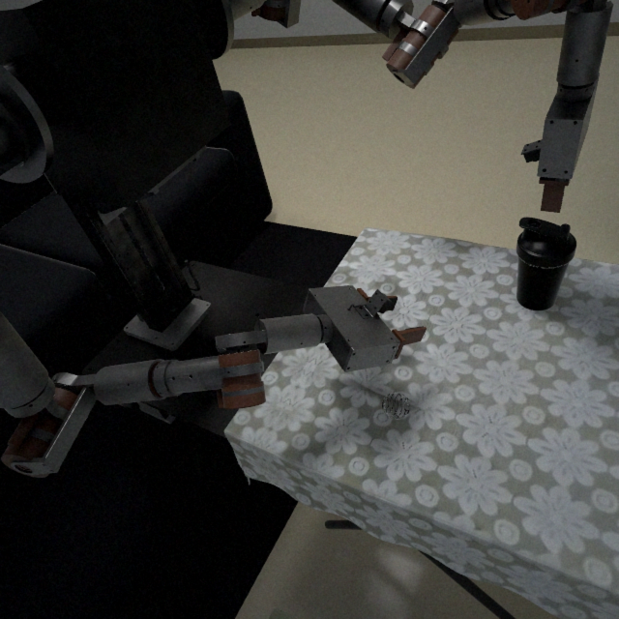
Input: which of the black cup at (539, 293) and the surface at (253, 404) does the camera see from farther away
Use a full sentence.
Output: Of the black cup at (539, 293) and the surface at (253, 404), the one sitting further away is the black cup at (539, 293).
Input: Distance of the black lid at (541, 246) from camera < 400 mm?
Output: no
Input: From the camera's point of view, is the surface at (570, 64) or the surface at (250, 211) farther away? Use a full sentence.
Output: Of the surface at (250, 211) and the surface at (570, 64), the more distant from the viewpoint is the surface at (250, 211).
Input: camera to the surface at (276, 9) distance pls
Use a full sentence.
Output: Seen from the camera, the surface at (276, 9) lies at a depth of 988 mm.
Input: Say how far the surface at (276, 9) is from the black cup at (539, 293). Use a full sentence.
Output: The surface at (276, 9) and the black cup at (539, 293) sit about 767 mm from each other.
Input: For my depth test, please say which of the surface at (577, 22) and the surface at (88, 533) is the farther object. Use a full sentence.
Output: Between the surface at (577, 22) and the surface at (88, 533), the more distant from the lens is the surface at (88, 533).
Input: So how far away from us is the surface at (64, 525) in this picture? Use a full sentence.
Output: From where the picture was taken, the surface at (64, 525) is about 1357 mm away.
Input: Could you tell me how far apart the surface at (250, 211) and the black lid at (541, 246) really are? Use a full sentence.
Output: distance from the surface at (250, 211) to the black lid at (541, 246) is roughly 1487 mm
